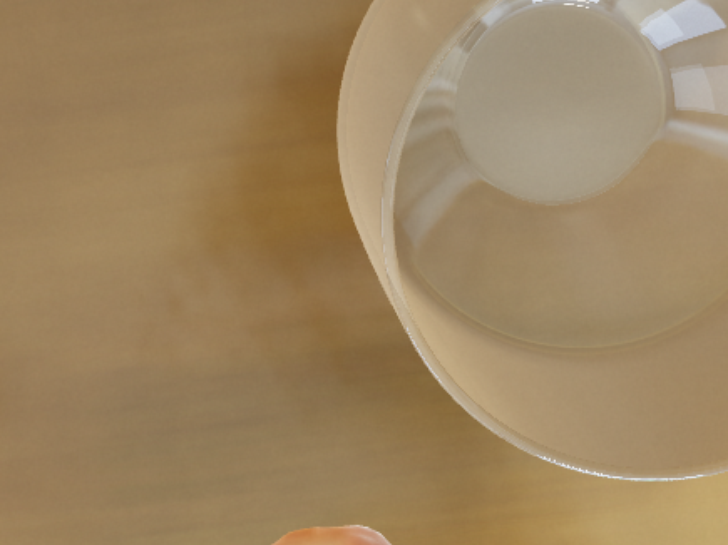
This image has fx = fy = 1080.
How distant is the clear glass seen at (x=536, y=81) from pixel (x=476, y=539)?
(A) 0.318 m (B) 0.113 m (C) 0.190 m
(B)
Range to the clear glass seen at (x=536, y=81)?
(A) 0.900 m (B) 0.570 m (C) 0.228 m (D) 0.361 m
(C)
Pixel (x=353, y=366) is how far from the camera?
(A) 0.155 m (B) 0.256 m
(B)
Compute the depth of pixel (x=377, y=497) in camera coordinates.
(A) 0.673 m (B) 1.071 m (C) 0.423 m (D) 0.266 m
(D)
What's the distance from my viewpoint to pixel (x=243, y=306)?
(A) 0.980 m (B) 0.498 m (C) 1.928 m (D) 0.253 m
(D)
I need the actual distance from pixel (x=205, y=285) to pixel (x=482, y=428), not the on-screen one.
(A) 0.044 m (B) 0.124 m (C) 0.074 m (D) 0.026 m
(C)
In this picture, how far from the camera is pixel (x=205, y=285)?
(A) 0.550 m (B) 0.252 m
(B)
